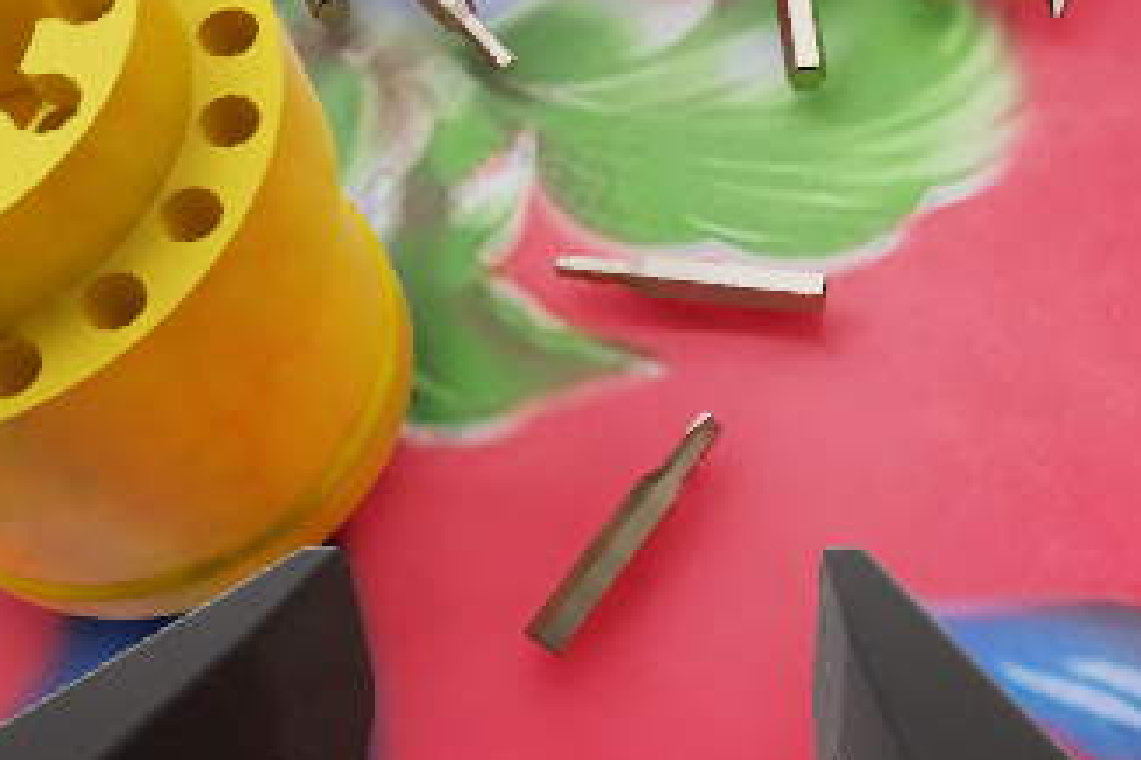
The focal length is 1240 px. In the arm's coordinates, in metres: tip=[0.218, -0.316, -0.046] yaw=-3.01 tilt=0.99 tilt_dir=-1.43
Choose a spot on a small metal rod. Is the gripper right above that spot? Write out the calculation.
Small metal rod: pixel (645, 495)
Going straight down, the gripper lands at: (621, 701)
Gap right in the picture: about 0.002 m
Gap up in the picture: about 0.018 m
Picture right, in the arm's axes = (cos(yaw), sin(yaw)) = (cos(-3.01), sin(-3.01)) = (-0.991, -0.131)
Picture up, in the arm's axes = (-sin(yaw), cos(yaw)) = (0.131, -0.991)
Move = gap right * picture right + gap up * picture up = 0.002 * (-0.991, -0.131) + 0.018 * (0.131, -0.991) = (0.000, -0.018) m
Goal = tip + move = (0.218, -0.316) + (0.000, -0.018) = (0.218, -0.334) m
Distance to move = sqrt(0.000^2 + (-0.018)^2) = 0.018 m
Lined up (within 0.02 m)? 0.018 < 0.02, so yes
